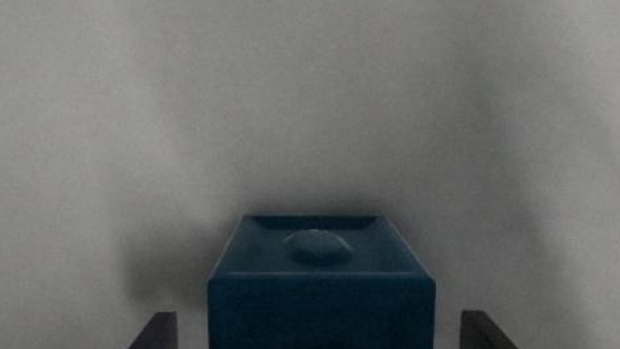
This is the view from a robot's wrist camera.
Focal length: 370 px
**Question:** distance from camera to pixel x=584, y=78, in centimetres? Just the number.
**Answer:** 13.4

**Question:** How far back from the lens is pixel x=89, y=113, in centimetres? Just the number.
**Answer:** 13.3

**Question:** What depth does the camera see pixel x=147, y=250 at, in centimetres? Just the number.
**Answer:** 14.3

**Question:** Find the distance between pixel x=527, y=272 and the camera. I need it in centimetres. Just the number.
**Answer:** 14.8

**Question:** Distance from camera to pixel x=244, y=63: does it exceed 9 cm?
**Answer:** Yes

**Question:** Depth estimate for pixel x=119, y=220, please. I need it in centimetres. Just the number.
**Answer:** 14.1

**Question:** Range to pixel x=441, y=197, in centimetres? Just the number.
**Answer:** 14.1

